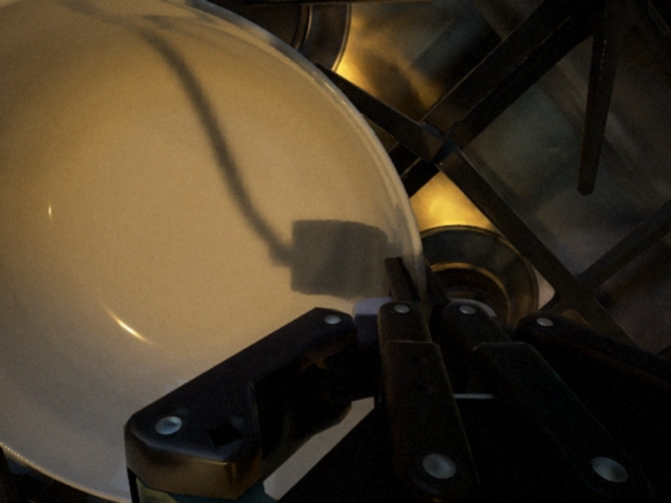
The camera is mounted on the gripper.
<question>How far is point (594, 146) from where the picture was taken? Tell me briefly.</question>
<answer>Somewhere near 232 millimeters.</answer>
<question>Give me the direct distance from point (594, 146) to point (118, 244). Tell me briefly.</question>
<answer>Somewhere around 227 millimeters.</answer>
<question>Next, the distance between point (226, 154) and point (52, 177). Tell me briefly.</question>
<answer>75 millimeters or so.</answer>
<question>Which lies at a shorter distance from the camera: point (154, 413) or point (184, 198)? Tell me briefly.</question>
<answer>Point (154, 413).</answer>
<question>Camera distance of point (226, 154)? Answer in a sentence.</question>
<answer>It's 199 millimeters away.</answer>
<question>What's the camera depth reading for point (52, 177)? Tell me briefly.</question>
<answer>Depth: 204 millimeters.</answer>
